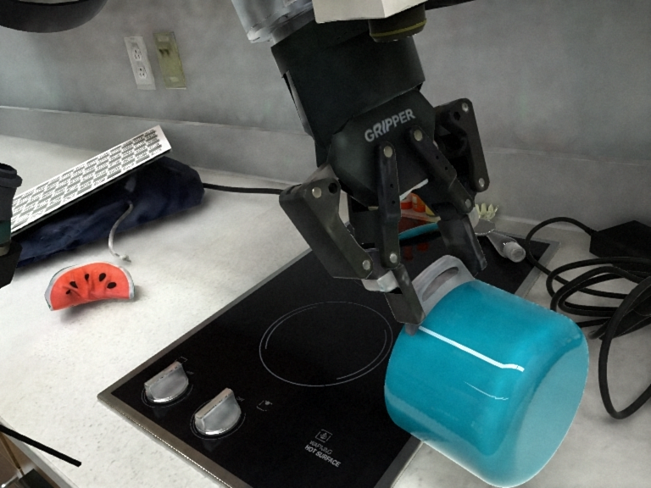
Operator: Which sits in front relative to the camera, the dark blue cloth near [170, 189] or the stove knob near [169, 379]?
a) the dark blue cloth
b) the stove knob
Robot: b
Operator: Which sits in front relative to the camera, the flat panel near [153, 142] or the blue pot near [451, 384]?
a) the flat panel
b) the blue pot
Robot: b
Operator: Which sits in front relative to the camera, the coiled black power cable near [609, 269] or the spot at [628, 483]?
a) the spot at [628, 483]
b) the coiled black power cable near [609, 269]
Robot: a
